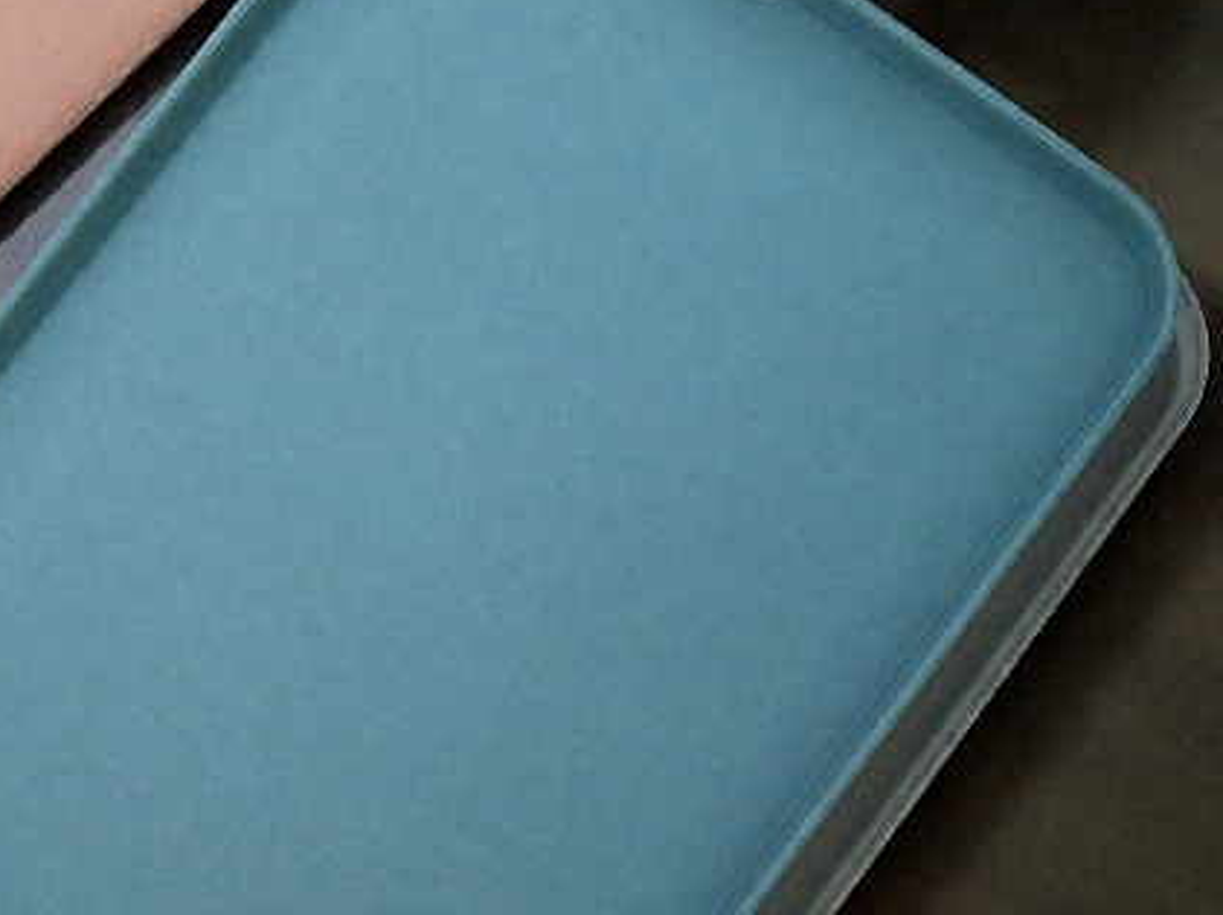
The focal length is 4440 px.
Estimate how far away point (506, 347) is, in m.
1.009
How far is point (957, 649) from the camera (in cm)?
102.2
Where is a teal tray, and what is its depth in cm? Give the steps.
Location: (451, 332)
Endpoints: (55, 235), (825, 813)
Size in pixels = sqrt((825 - 55)^2 + (813 - 235)^2) = 963 px
True size ≈ 21.8 cm
Distance = focal length * true size / size in pixels = 4440 * 21.8 / 963 = 100.5 cm
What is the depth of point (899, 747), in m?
1.018
